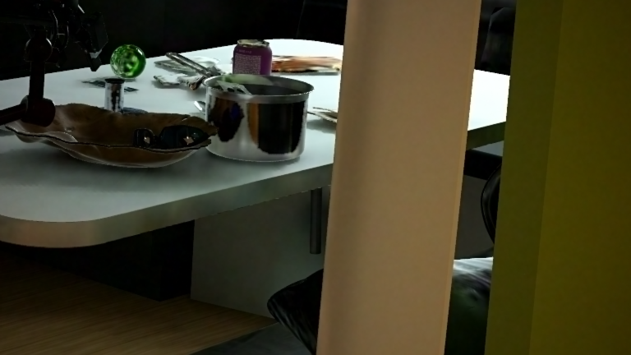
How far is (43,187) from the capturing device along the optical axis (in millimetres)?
2637

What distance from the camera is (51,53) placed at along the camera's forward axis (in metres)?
2.082

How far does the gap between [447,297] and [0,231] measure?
0.783 metres

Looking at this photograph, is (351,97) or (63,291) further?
(63,291)

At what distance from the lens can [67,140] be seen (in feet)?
9.098

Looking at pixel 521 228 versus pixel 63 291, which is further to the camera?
pixel 63 291

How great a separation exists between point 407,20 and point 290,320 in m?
0.558

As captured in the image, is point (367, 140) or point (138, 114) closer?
point (367, 140)

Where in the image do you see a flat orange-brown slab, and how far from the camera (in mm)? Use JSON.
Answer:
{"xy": [278, 60], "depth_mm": 3663}

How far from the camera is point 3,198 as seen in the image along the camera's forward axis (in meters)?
2.564

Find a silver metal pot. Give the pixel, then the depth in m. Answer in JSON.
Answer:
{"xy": [257, 131], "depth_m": 2.860}

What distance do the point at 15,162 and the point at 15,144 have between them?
12.1cm

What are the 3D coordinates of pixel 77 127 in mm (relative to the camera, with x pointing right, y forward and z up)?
(-362, 2902, 76)

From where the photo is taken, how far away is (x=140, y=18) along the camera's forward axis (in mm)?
4459

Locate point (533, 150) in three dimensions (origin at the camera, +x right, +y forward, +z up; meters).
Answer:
(0.215, 1.882, 0.026)

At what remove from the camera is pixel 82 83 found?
340.4cm

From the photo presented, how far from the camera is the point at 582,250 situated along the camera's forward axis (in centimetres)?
196.7

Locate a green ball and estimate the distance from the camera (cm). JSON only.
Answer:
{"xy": [131, 58], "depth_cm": 344.8}

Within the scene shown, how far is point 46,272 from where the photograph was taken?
15.806ft

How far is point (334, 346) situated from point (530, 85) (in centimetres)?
35.4
